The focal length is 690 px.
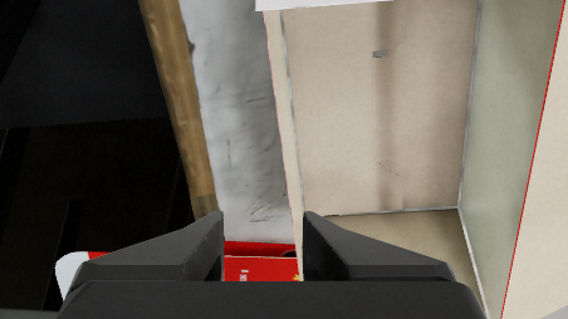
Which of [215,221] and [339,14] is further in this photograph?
[339,14]

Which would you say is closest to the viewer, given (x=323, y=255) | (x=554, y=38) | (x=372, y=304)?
(x=372, y=304)

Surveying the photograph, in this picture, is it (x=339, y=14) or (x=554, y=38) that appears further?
(x=339, y=14)

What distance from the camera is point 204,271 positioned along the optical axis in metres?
0.149

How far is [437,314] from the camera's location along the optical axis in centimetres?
11.0

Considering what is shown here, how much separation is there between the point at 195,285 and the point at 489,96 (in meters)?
0.234

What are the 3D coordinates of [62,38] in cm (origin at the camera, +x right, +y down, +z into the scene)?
(-34.2, -18.7, 105.5)

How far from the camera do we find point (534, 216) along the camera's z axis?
11.25 inches

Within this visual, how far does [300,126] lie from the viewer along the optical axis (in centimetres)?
36.7

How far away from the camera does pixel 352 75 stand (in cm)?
34.5

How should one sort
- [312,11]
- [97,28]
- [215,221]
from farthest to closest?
[97,28]
[312,11]
[215,221]

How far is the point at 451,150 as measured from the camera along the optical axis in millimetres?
380

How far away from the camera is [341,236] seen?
0.151m

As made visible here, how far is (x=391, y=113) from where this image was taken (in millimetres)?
362

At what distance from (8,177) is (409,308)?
3.751 feet

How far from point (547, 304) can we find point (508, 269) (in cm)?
5.1

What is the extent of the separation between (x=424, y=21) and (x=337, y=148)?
0.086m

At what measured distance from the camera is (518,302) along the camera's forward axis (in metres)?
0.327

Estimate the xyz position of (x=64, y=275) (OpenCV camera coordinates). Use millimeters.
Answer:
(-141, 75, 438)

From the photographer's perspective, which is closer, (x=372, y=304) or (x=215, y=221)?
(x=372, y=304)

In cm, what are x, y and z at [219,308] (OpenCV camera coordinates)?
(-1.1, 2.4, 11.3)

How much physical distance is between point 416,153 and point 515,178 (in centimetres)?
10.0

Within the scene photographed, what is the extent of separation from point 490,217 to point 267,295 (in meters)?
0.242
